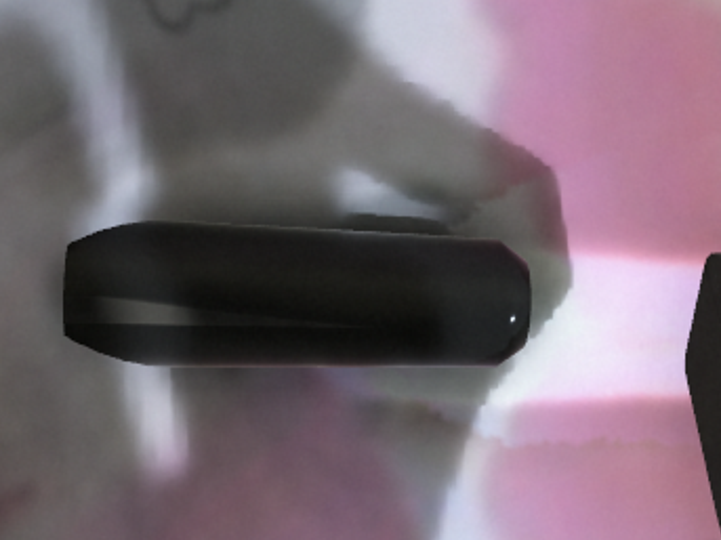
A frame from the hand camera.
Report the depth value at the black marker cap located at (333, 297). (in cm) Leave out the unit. 14.1
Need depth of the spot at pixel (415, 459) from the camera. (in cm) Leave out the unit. 15.8
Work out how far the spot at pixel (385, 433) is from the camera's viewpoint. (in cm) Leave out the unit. 15.8
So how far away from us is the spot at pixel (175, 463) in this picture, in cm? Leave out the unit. 14.7
